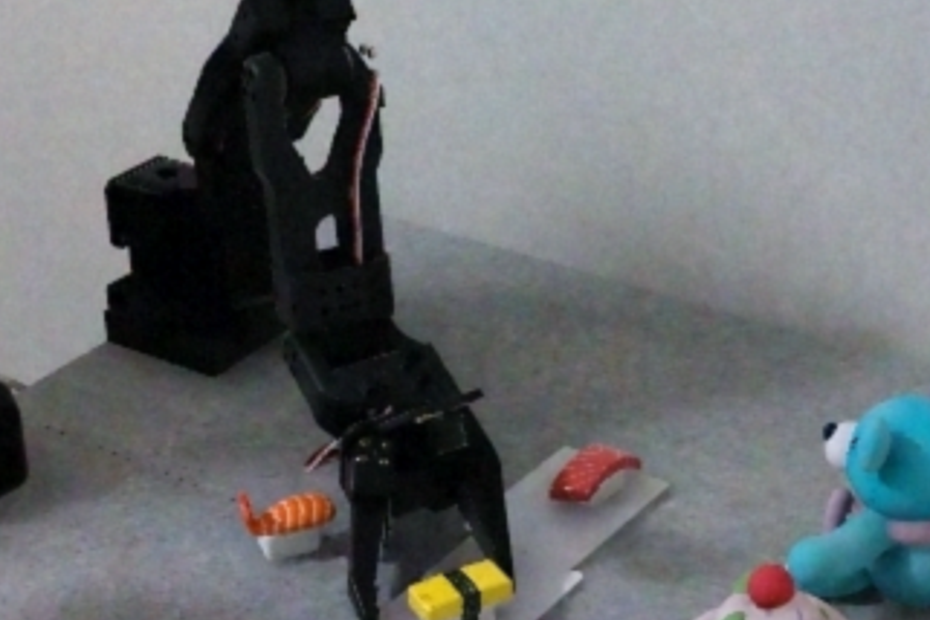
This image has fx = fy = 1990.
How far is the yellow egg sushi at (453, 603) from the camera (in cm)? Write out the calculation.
Real span ≈ 4.3 cm
Opposite edges: (420, 617), (509, 581)
Span in pixels = sqrt((509 - 420)^2 + (617 - 581)^2) = 96 px
Distance = focal length * real span / span in pixels = 1990 * 4.3 / 96 = 89.1 cm
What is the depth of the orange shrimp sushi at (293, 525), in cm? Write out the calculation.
Real span ≈ 3.6 cm
Opposite edges: (246, 525), (324, 525)
Span in pixels = 324 - 246 = 78 px
Distance = focal length * real span / span in pixels = 1990 * 3.6 / 78 = 91.8 cm
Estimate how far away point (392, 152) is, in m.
1.242
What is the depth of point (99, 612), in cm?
89.5
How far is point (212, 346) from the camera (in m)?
1.067
